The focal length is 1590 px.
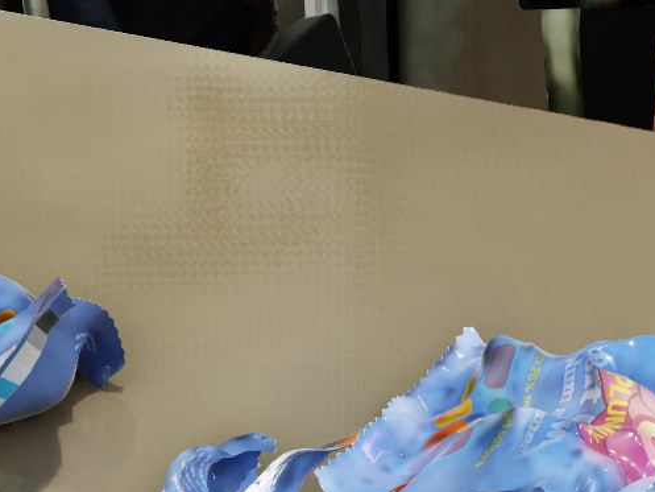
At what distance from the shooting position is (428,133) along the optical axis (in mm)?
416

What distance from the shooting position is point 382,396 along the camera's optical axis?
0.34 m

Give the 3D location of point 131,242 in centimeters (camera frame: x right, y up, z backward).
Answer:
(-4.8, 0.1, -38.6)

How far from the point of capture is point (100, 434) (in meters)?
0.33

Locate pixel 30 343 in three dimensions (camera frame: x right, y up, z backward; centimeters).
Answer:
(-6.0, -2.0, -32.0)

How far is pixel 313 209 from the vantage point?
15.46 inches

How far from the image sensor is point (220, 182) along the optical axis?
1.325ft

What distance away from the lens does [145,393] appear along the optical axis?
0.34 metres

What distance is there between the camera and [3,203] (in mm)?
402

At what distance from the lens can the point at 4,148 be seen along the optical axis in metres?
0.42

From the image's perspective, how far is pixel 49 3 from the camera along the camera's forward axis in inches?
43.35
